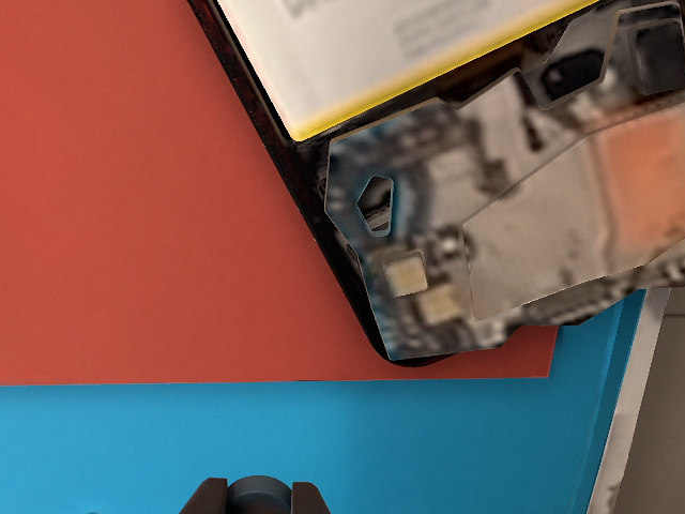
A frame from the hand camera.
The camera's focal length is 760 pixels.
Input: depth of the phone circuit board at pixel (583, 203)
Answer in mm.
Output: about 122 mm
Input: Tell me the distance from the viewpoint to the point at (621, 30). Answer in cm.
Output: about 11.1 cm
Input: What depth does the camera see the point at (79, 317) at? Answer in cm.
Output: about 13.8 cm
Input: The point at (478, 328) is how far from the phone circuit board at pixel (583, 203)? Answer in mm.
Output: about 28 mm
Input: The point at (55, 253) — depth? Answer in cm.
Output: about 13.3 cm
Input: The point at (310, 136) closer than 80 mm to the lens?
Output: no
